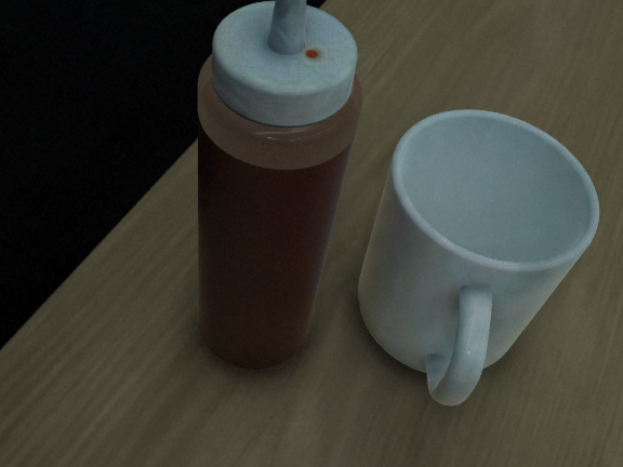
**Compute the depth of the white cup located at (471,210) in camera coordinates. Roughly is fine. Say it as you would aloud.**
thirty-three centimetres

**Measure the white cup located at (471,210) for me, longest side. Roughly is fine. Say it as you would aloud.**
eleven centimetres

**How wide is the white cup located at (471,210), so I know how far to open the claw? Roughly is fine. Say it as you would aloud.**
seven centimetres

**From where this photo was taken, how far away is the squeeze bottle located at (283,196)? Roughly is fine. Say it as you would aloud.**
twenty-two centimetres

